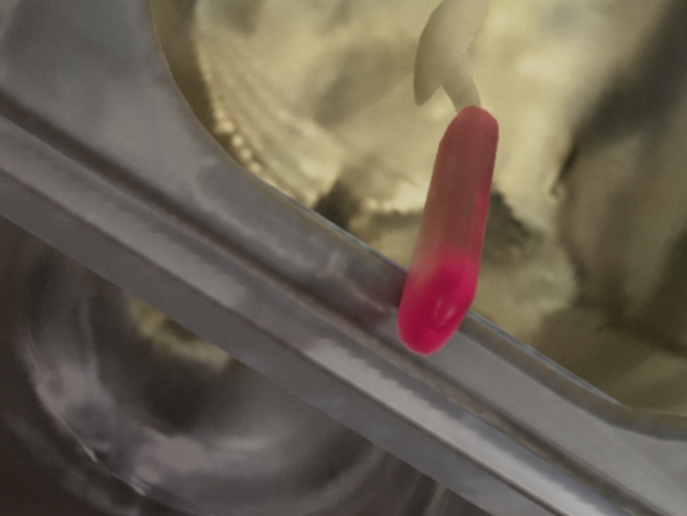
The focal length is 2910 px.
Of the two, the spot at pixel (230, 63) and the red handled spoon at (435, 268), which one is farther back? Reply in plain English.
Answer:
Between the spot at pixel (230, 63) and the red handled spoon at (435, 268), the more distant from the lens is the spot at pixel (230, 63).
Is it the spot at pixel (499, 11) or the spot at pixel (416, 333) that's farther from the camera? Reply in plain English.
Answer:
Between the spot at pixel (499, 11) and the spot at pixel (416, 333), the more distant from the lens is the spot at pixel (499, 11).
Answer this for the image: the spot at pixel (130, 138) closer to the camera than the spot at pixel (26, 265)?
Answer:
yes
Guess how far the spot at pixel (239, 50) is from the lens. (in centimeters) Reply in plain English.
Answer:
The spot at pixel (239, 50) is at a depth of 55.3 centimeters.
